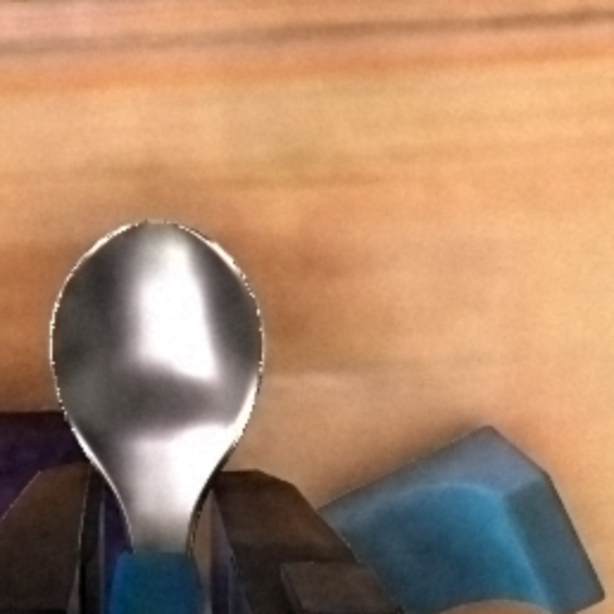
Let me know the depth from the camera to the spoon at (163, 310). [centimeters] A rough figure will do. 14cm
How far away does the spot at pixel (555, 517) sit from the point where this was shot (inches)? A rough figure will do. 7in
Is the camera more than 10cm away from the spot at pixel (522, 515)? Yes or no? Yes
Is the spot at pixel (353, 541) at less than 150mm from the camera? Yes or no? No
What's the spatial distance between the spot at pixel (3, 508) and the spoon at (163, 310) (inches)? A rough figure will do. 3in
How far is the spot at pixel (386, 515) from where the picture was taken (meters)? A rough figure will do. 0.20m
